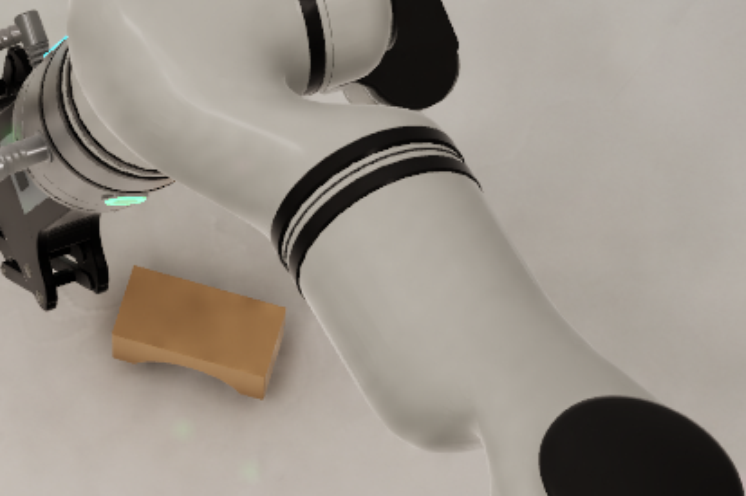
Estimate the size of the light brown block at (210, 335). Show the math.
Real size ≈ 6.1 cm
Endpoints: (119, 310), (277, 355)
Size in the image = √((277 - 119)² + (355 - 310)²) = 164 px
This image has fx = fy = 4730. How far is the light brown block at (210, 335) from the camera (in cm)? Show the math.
Depth = focal length × real size / size in the image = 4730 × 6.1 / 164 = 175.9 cm
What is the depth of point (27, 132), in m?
1.519
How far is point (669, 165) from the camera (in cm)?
180.9
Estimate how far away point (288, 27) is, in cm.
134.4
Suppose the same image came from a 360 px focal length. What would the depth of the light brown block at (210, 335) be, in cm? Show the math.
Depth = focal length × real size / size in the image = 360 × 6.1 / 164 = 13.4 cm
